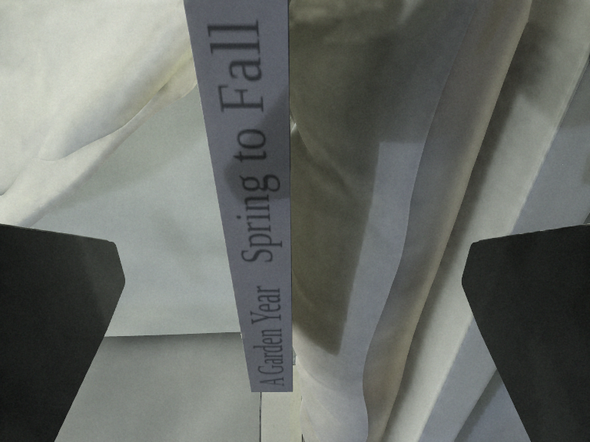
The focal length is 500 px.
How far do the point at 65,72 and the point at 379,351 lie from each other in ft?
1.016

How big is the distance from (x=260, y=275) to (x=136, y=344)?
1.043m

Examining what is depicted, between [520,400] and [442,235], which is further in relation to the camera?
[442,235]

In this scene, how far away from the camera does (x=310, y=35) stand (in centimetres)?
13.7

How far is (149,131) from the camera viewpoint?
2.229 ft

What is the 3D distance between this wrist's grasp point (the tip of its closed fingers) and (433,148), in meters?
0.050

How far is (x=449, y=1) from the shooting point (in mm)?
96

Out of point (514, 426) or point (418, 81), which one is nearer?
point (418, 81)

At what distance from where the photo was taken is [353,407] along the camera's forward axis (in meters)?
0.262

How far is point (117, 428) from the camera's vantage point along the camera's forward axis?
0.976m

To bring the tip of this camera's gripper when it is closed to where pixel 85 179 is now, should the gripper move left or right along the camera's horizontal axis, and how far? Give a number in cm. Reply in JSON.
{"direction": "left", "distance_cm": 17.6}

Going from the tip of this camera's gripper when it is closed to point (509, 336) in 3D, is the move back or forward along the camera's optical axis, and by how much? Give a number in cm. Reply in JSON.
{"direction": "back", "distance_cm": 2.1}

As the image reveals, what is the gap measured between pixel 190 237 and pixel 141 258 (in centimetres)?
11.0

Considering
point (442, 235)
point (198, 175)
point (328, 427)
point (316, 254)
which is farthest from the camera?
point (198, 175)

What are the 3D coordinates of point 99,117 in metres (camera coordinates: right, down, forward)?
(-0.145, -0.077, 0.371)

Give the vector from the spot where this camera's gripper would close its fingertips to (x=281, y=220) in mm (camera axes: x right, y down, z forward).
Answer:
(-3, -9, 21)

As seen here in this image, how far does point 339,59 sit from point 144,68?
253 mm

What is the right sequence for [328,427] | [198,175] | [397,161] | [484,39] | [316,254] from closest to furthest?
1. [484,39]
2. [397,161]
3. [316,254]
4. [328,427]
5. [198,175]

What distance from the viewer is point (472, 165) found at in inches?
6.08

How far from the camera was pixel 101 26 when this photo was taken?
35.2cm

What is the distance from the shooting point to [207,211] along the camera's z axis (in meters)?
0.797

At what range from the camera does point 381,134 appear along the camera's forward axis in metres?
0.131

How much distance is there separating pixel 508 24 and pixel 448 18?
0.053ft

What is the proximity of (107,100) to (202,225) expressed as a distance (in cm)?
47.2

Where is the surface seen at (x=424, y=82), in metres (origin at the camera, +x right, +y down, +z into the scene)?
(0.029, -0.031, 0.112)

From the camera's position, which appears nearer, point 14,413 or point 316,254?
point 14,413

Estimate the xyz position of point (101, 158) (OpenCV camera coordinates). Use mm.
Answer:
(-157, -51, 403)
